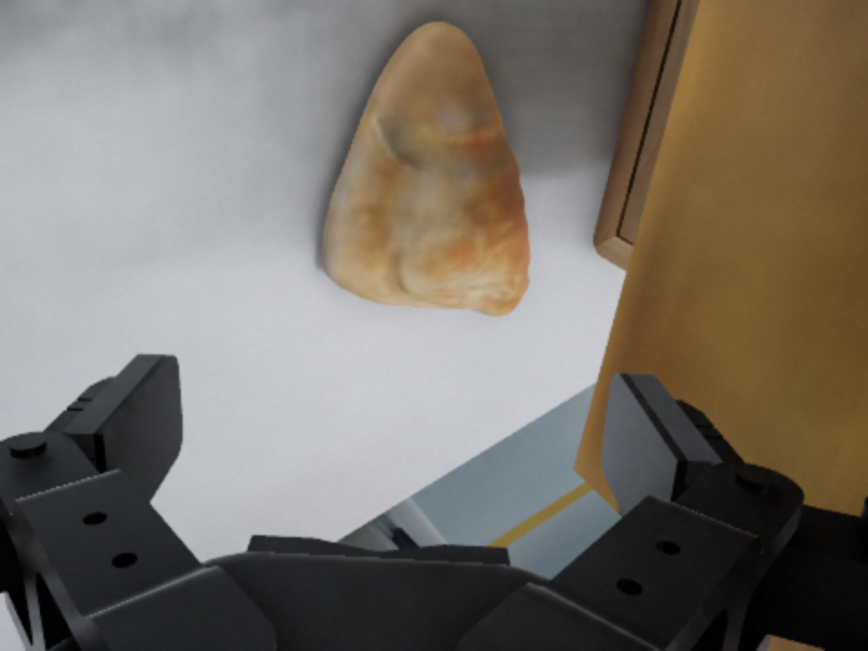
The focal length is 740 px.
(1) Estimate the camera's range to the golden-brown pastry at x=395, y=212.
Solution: 12.4 in
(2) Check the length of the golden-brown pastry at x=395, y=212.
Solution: 4.8 in
